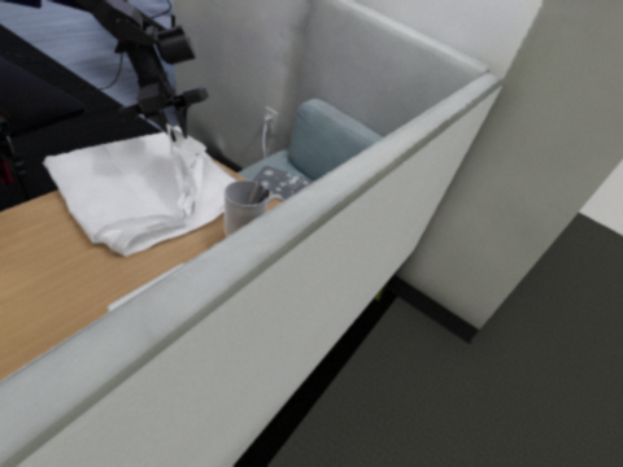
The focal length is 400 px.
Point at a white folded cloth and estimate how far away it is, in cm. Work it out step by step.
Position in the image: (151, 195)
Edges: (70, 212), (212, 160)
Apparent span = √((212 - 70)² + (212 - 160)²) = 151 px
True span ≈ 35.2 cm
Depth = focal length × true span / apparent span = 400 × 35.2 / 151 = 93.2 cm
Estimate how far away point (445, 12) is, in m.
1.225
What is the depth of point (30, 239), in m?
0.775
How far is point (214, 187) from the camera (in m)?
1.006
